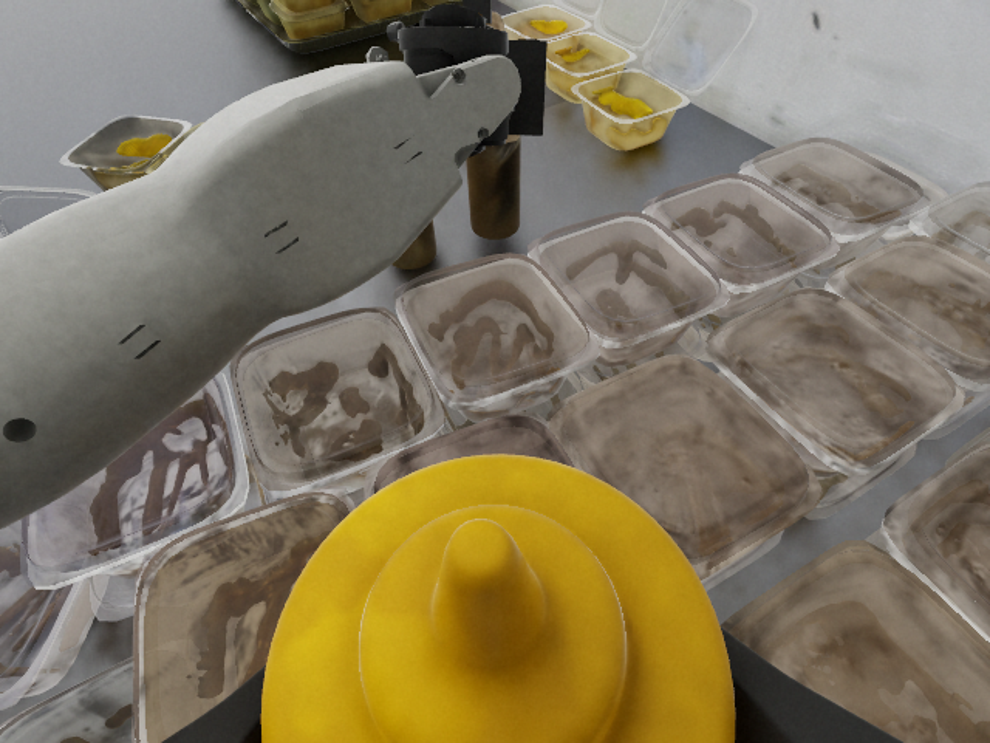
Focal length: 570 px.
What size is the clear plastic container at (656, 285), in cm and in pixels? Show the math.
Actual span ≈ 12.1 cm
Edges: (592, 218), (674, 344)
Apparent span = √((674 − 592)² + (344 − 218)²) = 150 px
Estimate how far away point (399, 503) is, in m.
0.080
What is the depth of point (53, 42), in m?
1.064
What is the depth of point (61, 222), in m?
0.240
